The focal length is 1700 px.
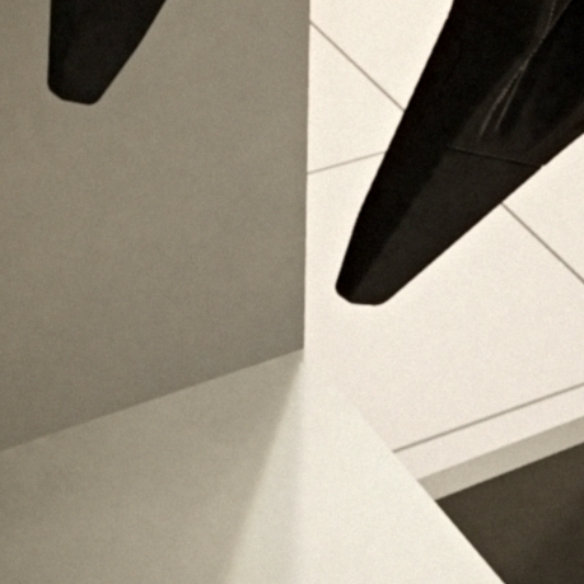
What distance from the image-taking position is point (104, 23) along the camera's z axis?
1.079 feet

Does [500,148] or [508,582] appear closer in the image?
[500,148]

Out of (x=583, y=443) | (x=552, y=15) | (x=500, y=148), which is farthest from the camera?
(x=583, y=443)

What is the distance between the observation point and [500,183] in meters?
0.280

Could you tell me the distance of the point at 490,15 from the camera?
25.3 centimetres

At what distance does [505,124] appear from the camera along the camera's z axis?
270 mm

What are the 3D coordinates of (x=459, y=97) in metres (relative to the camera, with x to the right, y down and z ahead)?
(0.026, -0.030, 0.259)

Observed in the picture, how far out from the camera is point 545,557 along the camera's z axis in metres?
0.660

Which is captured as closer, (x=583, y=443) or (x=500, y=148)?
(x=500, y=148)

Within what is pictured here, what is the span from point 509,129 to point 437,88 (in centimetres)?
1.6

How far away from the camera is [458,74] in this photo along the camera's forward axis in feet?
0.850

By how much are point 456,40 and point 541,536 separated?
419mm

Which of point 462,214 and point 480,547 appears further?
point 480,547

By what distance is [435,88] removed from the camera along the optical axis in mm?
263

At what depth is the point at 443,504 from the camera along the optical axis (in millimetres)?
608

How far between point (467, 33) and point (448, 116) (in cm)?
1.3

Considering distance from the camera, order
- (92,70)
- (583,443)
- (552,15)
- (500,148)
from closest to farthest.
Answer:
(552,15)
(500,148)
(92,70)
(583,443)

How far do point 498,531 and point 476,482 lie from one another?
0.033 meters

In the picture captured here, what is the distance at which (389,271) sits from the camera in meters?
0.281

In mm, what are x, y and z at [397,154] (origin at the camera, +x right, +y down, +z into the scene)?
(17, -22, 269)

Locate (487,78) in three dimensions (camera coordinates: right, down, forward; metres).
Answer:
(0.029, -0.032, 0.255)

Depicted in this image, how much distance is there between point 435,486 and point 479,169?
349 millimetres
